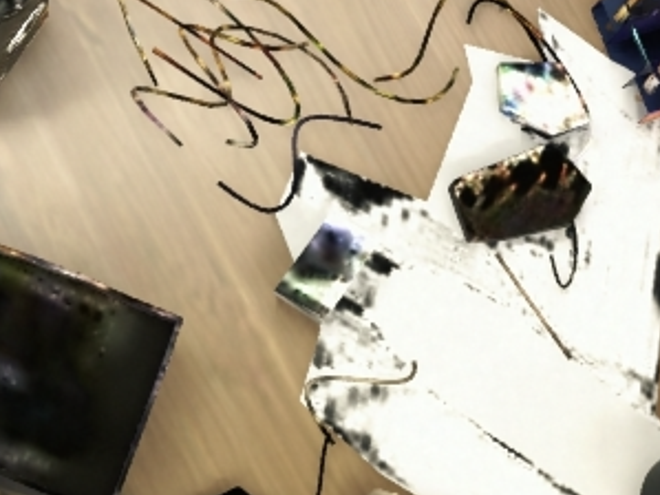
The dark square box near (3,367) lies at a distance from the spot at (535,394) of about 0.49 m.
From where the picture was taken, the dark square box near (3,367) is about 1.70 m away.
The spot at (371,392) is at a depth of 1.84 m.
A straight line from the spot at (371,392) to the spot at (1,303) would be 0.35 m long.
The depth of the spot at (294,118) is 1.89 m.
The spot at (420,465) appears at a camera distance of 1.83 m.
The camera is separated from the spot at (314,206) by 1.87 m.
